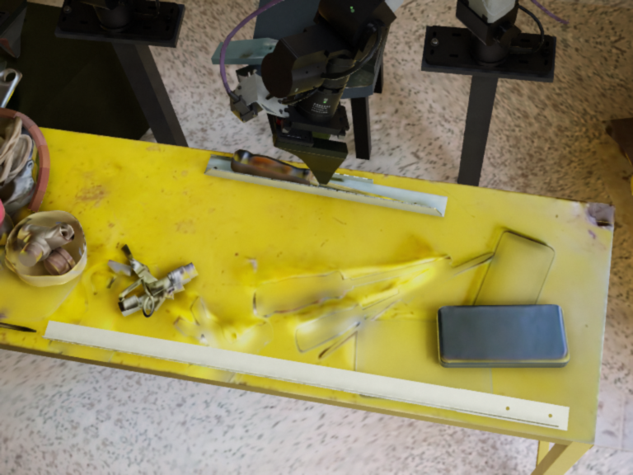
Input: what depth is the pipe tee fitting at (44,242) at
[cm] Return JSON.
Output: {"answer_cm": 141}
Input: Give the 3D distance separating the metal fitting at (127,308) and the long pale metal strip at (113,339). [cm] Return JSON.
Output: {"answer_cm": 5}
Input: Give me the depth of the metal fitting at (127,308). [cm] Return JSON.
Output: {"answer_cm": 140}
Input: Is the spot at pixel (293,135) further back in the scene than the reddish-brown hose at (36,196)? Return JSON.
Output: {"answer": false}
